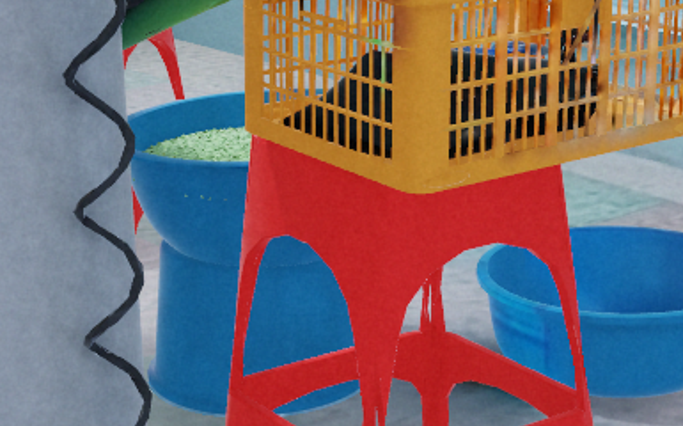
The picture puts the orange plastic crate at pixel (651,121) at a depth of 181 cm.
Between pixel (515,220) and pixel (20,325), the one closer to the camera is pixel (20,325).
Of pixel (327,347) and the stool at pixel (309,197), the one nearer the lens is the stool at pixel (309,197).
